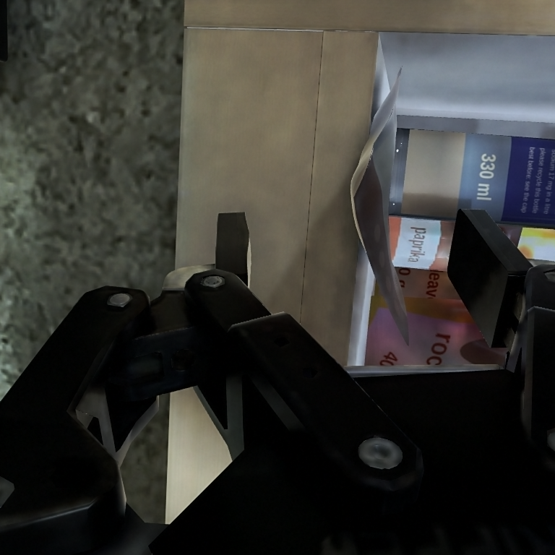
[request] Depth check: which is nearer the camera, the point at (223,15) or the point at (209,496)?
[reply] Should be the point at (209,496).
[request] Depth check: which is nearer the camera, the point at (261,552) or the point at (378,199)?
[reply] Should be the point at (261,552).
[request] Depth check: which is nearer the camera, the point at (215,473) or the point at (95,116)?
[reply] Should be the point at (215,473).
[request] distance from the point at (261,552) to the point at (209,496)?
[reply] Roughly 0.5 inches in a straight line.
